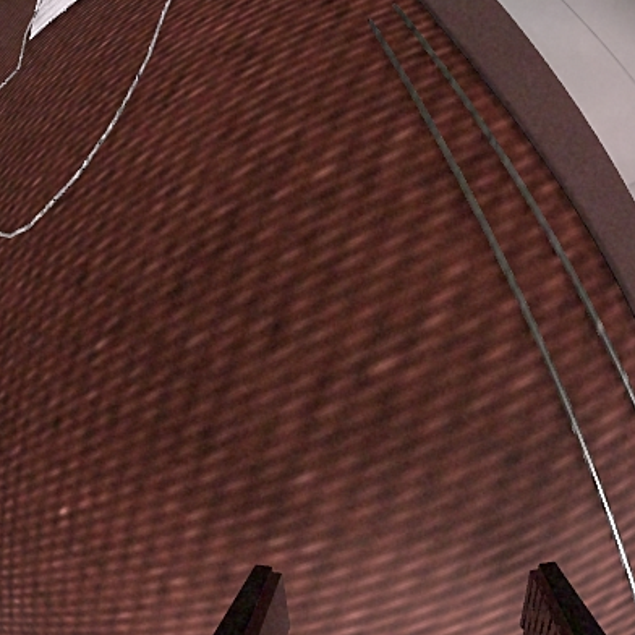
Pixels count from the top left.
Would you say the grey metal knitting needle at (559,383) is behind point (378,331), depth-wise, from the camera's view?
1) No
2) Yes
1

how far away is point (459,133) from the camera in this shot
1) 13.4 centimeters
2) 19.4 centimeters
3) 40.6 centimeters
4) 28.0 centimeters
1

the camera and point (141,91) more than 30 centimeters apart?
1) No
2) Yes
1

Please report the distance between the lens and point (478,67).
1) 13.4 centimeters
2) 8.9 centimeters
1

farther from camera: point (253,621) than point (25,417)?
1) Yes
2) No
2

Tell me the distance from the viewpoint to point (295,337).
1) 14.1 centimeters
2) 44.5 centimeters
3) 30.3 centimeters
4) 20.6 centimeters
1

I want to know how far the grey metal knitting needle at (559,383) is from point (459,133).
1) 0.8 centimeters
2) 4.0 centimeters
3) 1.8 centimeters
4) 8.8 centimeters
4

